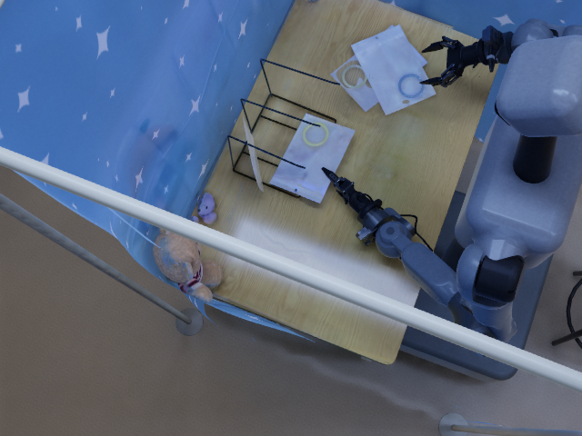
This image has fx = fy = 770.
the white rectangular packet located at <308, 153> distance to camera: 2.2 m
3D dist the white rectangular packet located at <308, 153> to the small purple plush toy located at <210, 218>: 0.3 m
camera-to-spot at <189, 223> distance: 0.9 m
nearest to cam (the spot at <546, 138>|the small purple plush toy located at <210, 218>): the spot at <546, 138>
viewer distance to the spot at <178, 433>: 2.8 m
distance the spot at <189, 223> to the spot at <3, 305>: 2.2 m
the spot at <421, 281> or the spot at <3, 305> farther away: the spot at <3, 305>
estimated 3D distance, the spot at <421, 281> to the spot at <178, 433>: 1.3 m
